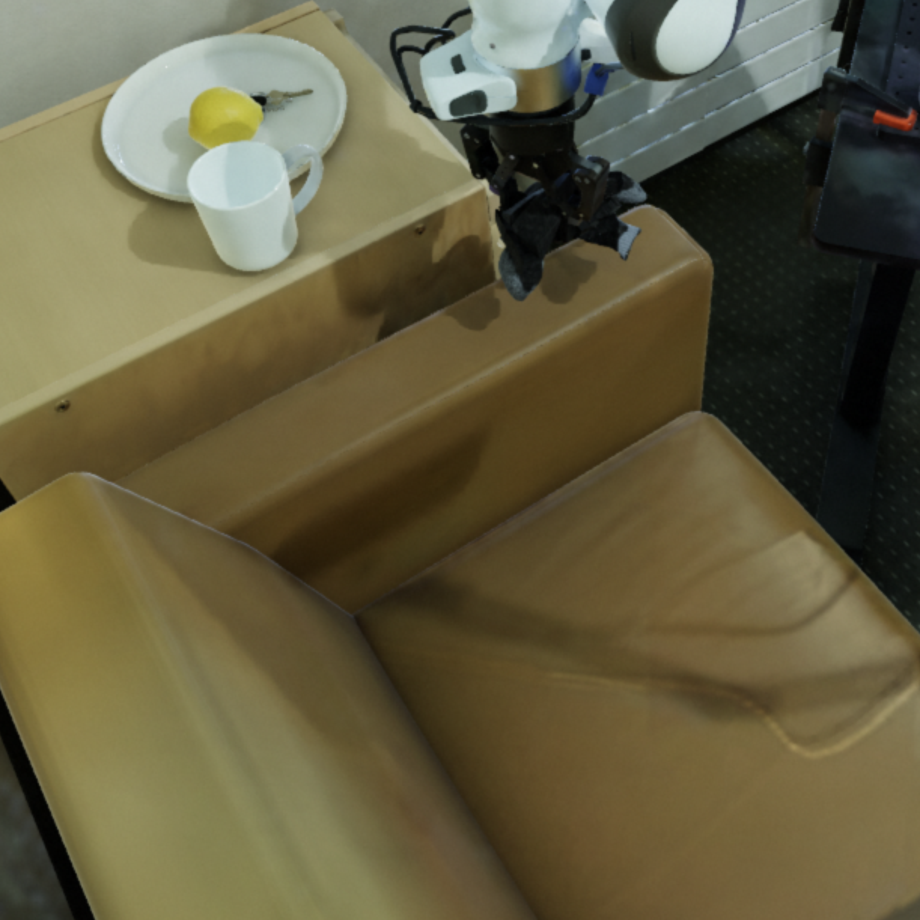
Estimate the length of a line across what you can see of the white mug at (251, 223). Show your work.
Physical size ≈ 12.4 cm
Edge pixels: (249, 271), (257, 141)
Size in pixels = √((257 − 249)² + (271 − 141)²) = 130 px
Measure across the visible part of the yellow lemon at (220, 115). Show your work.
Physical size ≈ 7.7 cm
Edge pixels: (188, 123), (261, 107)
Size in pixels = √((261 − 188)² + (123 − 107)²) = 75 px
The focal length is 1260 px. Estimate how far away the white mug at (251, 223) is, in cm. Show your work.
Distance from the camera = focal length × physical size / size in pixels = 1260 × 12.4 / 130 = 120.2 cm
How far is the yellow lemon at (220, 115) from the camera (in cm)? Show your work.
Distance from the camera = focal length × physical size / size in pixels = 1260 × 7.7 / 75 = 129.4 cm
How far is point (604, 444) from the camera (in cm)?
141.5
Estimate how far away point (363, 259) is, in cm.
126.1
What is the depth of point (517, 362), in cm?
120.5
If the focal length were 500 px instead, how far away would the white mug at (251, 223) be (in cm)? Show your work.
Distance from the camera = focal length × physical size / size in pixels = 500 × 12.4 / 130 = 47.7 cm
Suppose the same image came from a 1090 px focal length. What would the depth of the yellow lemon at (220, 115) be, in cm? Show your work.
Distance from the camera = focal length × physical size / size in pixels = 1090 × 7.7 / 75 = 111.9 cm
